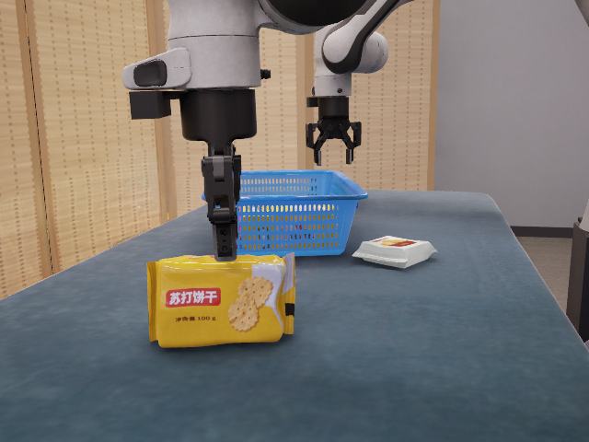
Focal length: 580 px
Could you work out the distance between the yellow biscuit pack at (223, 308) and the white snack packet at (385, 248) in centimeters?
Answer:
36.3
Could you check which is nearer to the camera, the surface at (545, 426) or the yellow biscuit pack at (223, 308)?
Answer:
surface at (545, 426)
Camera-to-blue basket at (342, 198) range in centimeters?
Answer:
89.8
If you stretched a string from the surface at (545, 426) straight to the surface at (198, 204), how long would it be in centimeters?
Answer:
174.9
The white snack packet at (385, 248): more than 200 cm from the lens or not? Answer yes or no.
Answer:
no
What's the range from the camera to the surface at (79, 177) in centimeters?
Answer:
172.9
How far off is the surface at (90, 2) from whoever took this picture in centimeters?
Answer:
171.5
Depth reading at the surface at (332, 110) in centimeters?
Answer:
138.1
